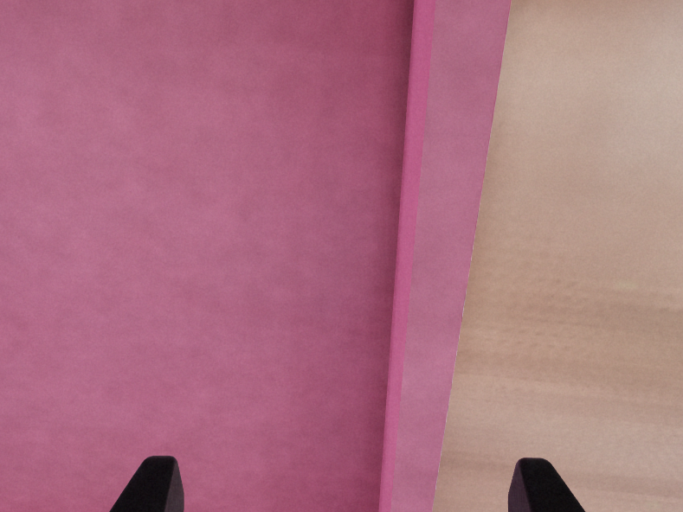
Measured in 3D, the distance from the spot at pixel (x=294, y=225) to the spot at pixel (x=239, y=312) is 3 cm.
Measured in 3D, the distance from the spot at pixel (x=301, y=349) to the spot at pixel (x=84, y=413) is 6 cm.
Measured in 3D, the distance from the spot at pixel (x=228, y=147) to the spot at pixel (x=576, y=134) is 6 cm.
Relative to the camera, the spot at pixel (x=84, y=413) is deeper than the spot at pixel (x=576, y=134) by 5 cm.
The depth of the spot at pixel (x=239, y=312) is 17 cm.
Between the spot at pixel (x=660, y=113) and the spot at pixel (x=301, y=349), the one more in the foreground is the spot at pixel (x=660, y=113).
